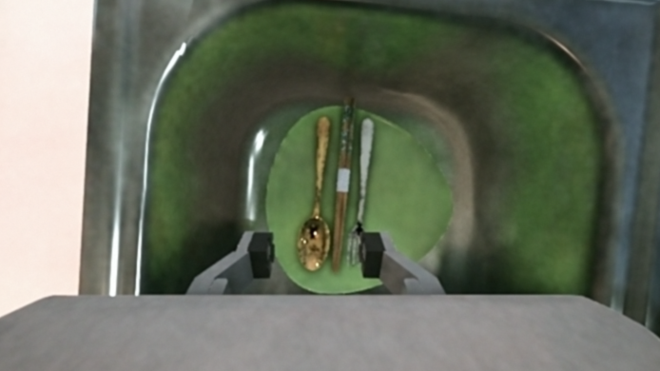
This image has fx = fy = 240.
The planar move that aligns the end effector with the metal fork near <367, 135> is 6 cm to the right and 1 cm up.
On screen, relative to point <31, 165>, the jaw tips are lower.
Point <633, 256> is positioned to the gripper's right.
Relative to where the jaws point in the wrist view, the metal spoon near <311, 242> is 12 cm down.
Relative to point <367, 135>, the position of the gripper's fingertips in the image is lower.
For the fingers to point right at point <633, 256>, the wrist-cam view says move down.
